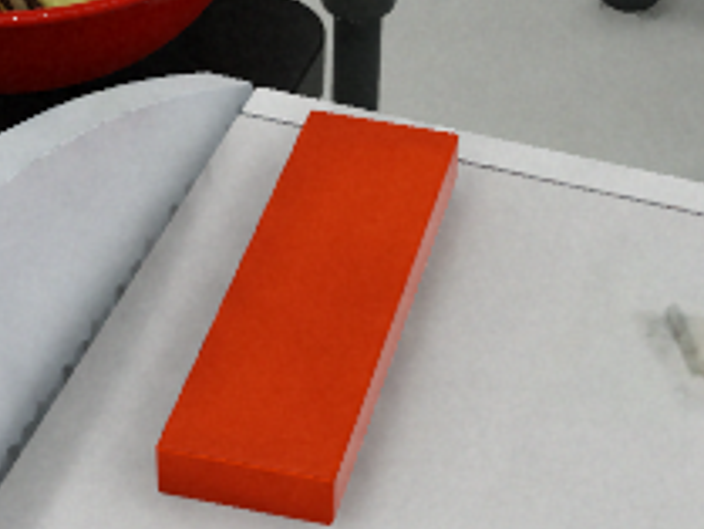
### What's the camera depth reading for the orange red block at [338, 304]? In m, please.
Looks like 0.380 m.

### Roughly how much farther back than the point at [55, 200] is the point at [277, 166]? In m, please.
Estimated 0.059 m.

### Tell me the distance from the viewpoint to the point at [149, 207]. In m, please.
0.408 m from the camera.

### Could you estimate how far the point at [176, 240] is from the camera? In m, please.
It's 0.409 m away.

### how far apart the point at [55, 200] and the orange red block at [338, 304]
In m, please.
Somewhere around 0.051 m.

### I want the one farther from the camera, the point at [503, 234] or the point at [119, 32].
That's the point at [119, 32].

### Is the point at [163, 406] more distant from the camera than 0.2 m? Yes or no?
yes

### In three-dimensional space, how far apart are the point at [277, 166] and the point at [176, 240]? In m, please.
Close to 0.028 m.

